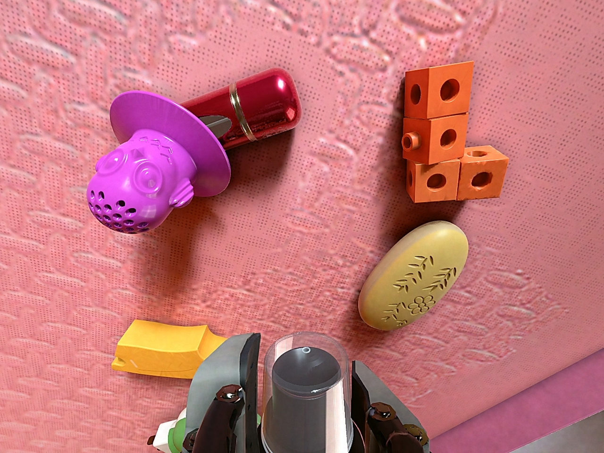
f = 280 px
Prompt: Please work out how wide the beige oval engraved case is.
Response: ~1.6 inches

Prompt: What depth does the camera see the beige oval engraved case at?
Response: ~5.9 inches

Prompt: Okay, and how long is the beige oval engraved case?
Response: ~3.1 inches

Prompt: In the actual world, the beige oval engraved case @ (413, 261) is how far from the orange linked cubes @ (447, 135)?
Response: ~2.5 inches

Prompt: distance camera the orange linked cubes @ (447, 135)
Response: ~5.2 inches

